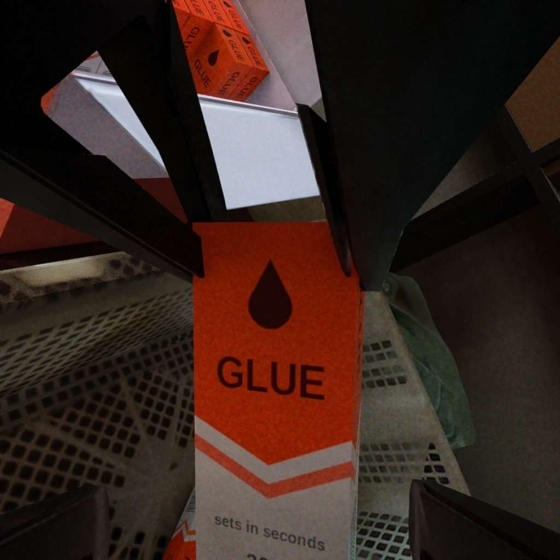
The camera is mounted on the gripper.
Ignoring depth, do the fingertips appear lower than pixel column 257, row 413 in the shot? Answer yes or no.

Yes.

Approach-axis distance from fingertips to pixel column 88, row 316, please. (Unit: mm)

That'd be 163 mm.

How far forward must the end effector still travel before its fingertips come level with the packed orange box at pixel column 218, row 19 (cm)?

26.4 cm from the fingertips.

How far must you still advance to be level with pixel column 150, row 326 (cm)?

Close to 25.9 cm.

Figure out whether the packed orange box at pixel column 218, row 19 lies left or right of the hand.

Looks like left.

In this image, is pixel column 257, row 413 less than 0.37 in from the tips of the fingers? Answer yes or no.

no

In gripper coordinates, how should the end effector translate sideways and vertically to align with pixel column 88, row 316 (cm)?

It's 11.5 cm to the left and 1.2 cm up in the gripper's frame.

